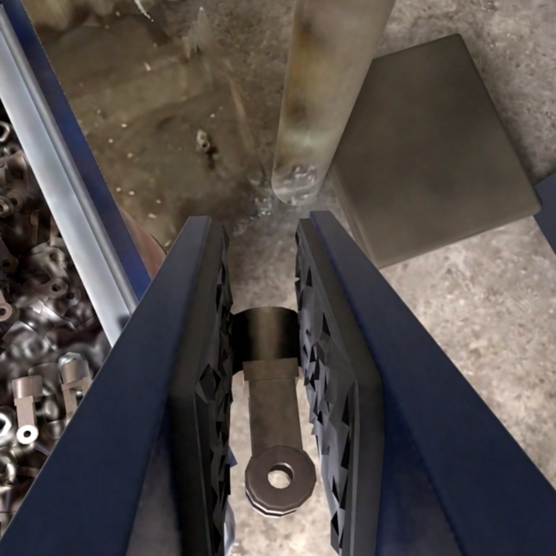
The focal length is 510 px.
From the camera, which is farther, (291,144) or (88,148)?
(291,144)

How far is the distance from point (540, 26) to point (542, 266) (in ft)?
1.615

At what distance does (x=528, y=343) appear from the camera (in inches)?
35.21

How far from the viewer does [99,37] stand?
95.2cm

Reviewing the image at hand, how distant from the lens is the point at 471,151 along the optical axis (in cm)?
90.2

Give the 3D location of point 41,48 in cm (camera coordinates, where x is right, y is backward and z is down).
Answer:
(-17.8, -38.4, -17.3)

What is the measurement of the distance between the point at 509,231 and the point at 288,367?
0.952m

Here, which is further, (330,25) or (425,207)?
(425,207)

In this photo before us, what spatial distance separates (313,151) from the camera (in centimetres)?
69.2

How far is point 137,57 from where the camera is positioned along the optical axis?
94.9cm

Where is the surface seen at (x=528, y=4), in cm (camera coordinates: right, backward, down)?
(50.4, -102.6, -55.0)

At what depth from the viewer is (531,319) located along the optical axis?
0.903 m

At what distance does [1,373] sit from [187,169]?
69.2 centimetres

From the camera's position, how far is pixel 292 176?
78.9 centimetres

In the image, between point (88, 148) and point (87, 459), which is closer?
point (87, 459)

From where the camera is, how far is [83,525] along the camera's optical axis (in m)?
0.027

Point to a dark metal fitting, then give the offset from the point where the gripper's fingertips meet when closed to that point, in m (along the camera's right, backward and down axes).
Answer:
(277, 430), offset (0.002, 0.012, 0.022)

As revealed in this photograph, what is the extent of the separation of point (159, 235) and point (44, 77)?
0.516m
